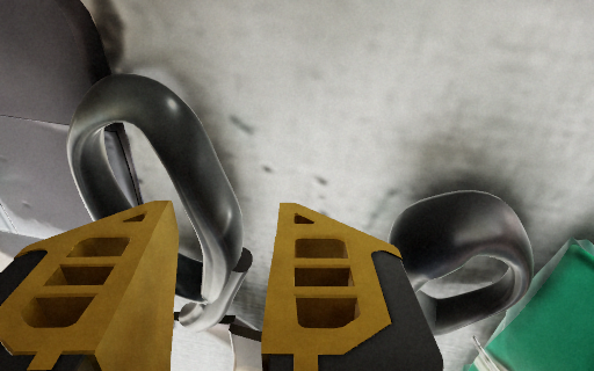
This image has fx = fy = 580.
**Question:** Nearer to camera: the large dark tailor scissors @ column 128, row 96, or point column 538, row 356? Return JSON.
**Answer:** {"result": "large dark tailor scissors @ column 128, row 96"}

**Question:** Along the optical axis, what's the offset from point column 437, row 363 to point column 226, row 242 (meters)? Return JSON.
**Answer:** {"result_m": 0.081}

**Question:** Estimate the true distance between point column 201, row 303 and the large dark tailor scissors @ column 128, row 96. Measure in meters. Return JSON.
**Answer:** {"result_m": 0.085}

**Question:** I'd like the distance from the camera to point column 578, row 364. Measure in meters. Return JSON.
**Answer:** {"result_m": 0.163}

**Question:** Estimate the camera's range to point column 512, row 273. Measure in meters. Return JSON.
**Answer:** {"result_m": 0.158}

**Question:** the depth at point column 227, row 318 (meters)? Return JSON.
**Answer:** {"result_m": 0.217}

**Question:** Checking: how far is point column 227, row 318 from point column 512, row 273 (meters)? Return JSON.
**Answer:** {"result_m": 0.106}

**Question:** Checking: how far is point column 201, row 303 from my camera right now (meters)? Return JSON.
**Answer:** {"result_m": 0.195}

